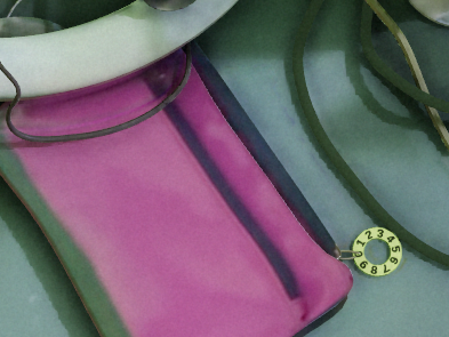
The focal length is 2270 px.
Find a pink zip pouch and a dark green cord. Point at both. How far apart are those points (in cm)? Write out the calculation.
Pink zip pouch: pixel (158, 211), depth ≈ 100.1 cm
Dark green cord: pixel (298, 42), depth ≈ 102.7 cm
Gap across the image ≈ 9.9 cm
Depth gap = 102.7 - 100.1 = 2.6 cm
Distance = √(gap across the image² + depth gap²) = √(9.9² + 2.6²) = 10.2 cm
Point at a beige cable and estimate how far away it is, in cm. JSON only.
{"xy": [381, 11], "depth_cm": 100.7}
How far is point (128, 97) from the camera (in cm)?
101.1
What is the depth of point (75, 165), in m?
1.006
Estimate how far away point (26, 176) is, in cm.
100.7
